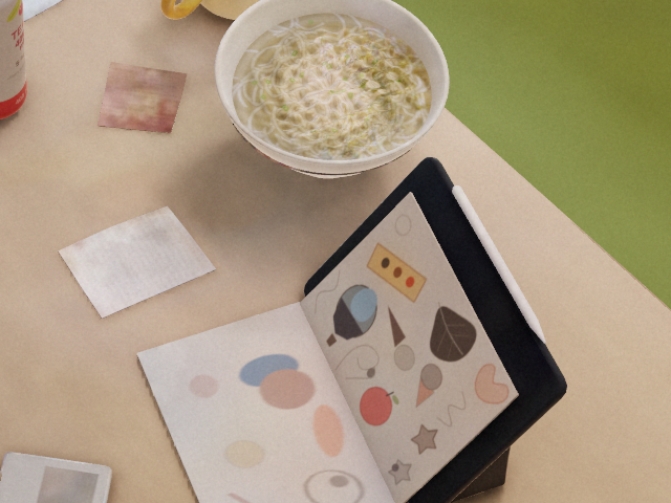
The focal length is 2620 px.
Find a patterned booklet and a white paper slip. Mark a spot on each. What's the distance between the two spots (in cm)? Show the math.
Patterned booklet: pixel (376, 348), depth ≈ 217.9 cm
White paper slip: pixel (152, 264), depth ≈ 226.0 cm
Gap in the image plane ≈ 20.8 cm
Depth gap = 226.0 − 217.9 = 8.1 cm
Straight-line distance = √(gap in the image plane² + depth gap²) = √(20.8² + 8.1²) = 22.3 cm
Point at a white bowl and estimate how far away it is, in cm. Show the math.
Pixel: (365, 83)
Edges: (217, 89), (448, 89)
Apparent size = 448 − 217 = 231 px
Physical size ≈ 20.1 cm
Depth = focal length × physical size ÷ apparent size = 2620 × 20.1 ÷ 231 = 228.0 cm
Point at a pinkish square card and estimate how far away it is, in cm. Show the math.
Pixel: (125, 107)
Edges: (103, 93), (179, 105)
Apparent size = √((179 − 103)² + (105 − 93)²) = 77 px
Physical size ≈ 6.9 cm
Depth = focal length × physical size ÷ apparent size = 2620 × 6.9 ÷ 77 = 234.8 cm
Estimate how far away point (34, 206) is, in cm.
228.7
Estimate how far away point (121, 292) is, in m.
2.240
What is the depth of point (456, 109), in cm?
275.3
